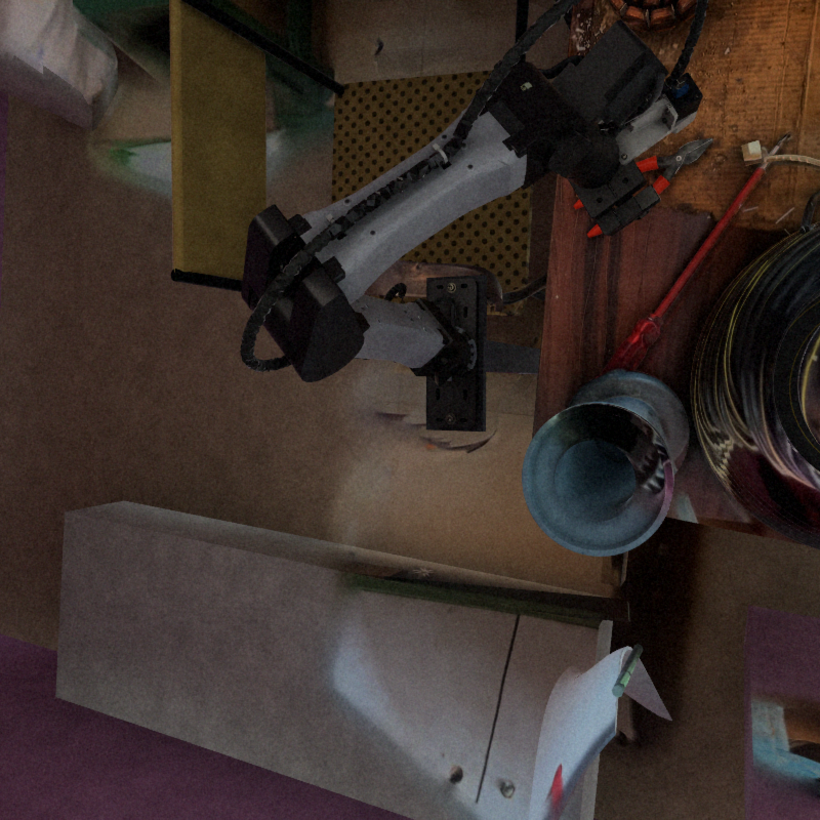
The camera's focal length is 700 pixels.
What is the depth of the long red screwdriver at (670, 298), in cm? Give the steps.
True span ≈ 32.3 cm
Edges: (601, 393), (769, 164)
Span in the image = √((769 - 601)² + (393 - 164)²) = 284 px
Distance from the camera = focal length · true span / span in the image = 700 · 32.3 / 284 = 79.6 cm
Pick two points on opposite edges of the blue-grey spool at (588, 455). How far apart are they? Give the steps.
True span ≈ 14.1 cm
Edges: (533, 438), (673, 482)
Span in the image = √((673 - 533)² + (482 - 438)²) = 147 px
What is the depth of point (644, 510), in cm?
67.9
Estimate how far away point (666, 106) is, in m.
0.668
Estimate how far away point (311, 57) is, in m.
1.866
